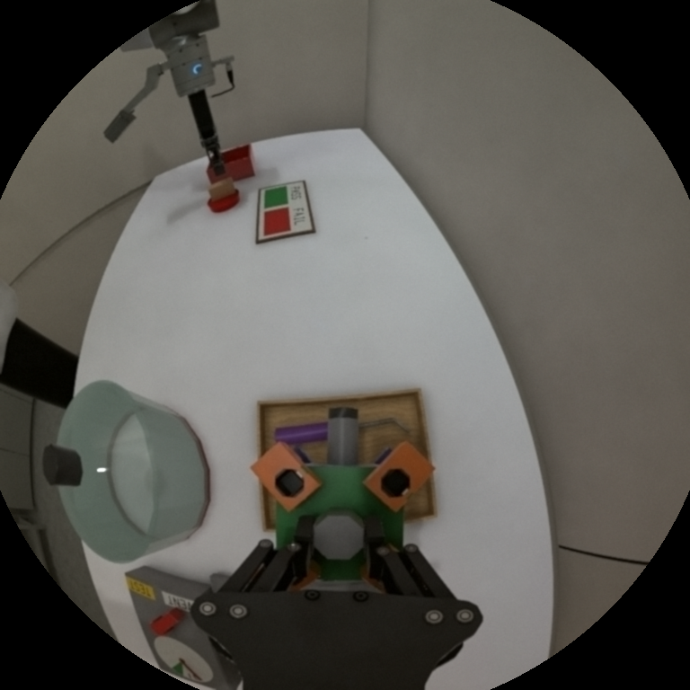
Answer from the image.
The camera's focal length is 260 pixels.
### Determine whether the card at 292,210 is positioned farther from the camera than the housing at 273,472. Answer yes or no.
Yes

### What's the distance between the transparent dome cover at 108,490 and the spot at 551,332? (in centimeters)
40 cm

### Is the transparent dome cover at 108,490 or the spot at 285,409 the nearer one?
The transparent dome cover at 108,490

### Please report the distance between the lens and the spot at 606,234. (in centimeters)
11 cm

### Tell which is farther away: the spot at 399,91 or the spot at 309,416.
The spot at 399,91

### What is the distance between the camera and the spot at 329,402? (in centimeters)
23 cm

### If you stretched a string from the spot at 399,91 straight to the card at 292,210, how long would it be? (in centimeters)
33 cm

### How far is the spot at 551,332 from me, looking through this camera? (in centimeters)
20 cm

